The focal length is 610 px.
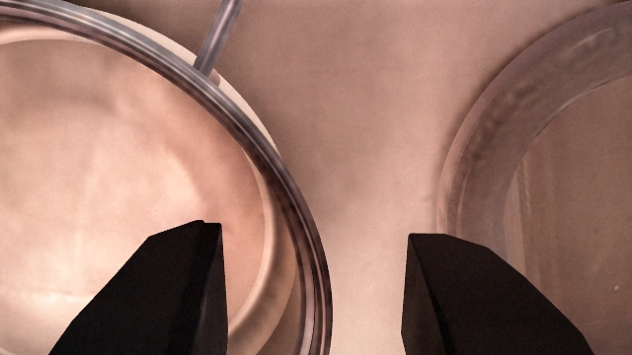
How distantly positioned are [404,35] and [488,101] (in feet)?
0.067

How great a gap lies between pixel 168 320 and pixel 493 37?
79 mm

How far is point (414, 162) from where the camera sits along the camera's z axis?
12.5cm

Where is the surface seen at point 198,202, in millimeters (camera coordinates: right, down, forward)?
(-23, 5, 122)

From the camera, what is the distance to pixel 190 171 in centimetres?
11.9

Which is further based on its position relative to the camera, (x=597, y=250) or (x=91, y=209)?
(x=597, y=250)

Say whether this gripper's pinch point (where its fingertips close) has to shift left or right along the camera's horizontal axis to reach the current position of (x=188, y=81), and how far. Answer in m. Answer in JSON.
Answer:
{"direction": "left", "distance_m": 0.019}

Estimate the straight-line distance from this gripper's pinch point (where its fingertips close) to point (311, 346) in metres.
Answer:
0.009

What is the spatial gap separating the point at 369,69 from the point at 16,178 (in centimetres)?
7.2

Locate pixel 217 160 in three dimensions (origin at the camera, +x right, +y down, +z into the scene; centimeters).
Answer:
(-1.9, -0.3, 11.8)

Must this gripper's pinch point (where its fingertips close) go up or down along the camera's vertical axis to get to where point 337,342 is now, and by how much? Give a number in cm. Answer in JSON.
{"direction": "down", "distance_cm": 1.9}

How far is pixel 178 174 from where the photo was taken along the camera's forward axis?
0.119 meters

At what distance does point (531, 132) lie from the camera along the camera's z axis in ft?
0.383

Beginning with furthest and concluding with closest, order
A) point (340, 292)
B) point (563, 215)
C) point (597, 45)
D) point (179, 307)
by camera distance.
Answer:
1. point (563, 215)
2. point (340, 292)
3. point (597, 45)
4. point (179, 307)

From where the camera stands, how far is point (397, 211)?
13.0 cm

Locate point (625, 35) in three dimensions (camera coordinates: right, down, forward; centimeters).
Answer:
(5.6, -2.6, 10.9)

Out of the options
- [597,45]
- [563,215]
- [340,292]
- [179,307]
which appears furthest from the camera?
[563,215]

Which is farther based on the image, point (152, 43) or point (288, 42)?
point (288, 42)

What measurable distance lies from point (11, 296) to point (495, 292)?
10.3cm

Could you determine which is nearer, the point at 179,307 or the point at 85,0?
the point at 179,307

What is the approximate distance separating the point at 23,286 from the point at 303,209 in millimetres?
75

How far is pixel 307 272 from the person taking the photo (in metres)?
0.098

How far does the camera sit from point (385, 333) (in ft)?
0.467

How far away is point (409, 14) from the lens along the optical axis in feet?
0.373

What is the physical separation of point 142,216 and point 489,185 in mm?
70

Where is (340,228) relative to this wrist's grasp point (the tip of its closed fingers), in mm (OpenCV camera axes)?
(4, -9, 28)

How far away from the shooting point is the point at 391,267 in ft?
0.444
